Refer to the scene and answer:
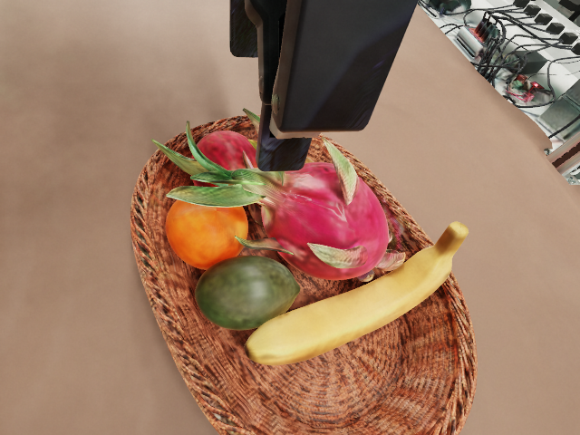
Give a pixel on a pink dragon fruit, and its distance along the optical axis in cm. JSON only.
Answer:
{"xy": [325, 239], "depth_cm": 24.0}

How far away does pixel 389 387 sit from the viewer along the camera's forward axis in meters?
0.268

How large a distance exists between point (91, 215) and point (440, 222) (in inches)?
16.50

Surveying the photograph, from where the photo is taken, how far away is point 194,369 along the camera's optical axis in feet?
0.673

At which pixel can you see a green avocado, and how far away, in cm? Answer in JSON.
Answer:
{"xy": [225, 293], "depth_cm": 22.5}

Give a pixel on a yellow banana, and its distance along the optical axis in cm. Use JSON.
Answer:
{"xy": [321, 323], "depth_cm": 24.0}

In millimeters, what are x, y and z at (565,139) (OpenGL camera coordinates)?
(527, 150, -584)

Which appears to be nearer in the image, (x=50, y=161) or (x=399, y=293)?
(x=399, y=293)

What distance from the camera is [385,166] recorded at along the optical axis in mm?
448

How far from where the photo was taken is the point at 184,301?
0.247 m

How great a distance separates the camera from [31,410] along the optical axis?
228mm

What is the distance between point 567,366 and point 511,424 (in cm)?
10.7

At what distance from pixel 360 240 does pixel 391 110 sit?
0.371 meters

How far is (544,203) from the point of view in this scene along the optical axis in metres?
0.469

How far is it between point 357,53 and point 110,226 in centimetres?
32.3

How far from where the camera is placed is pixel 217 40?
545mm

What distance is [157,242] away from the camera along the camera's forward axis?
0.263m

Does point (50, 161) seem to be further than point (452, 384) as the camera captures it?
Yes

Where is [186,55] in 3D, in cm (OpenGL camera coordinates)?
(-17.1, 26.7, -50.3)

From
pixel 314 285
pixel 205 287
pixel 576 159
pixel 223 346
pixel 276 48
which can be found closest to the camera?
pixel 276 48
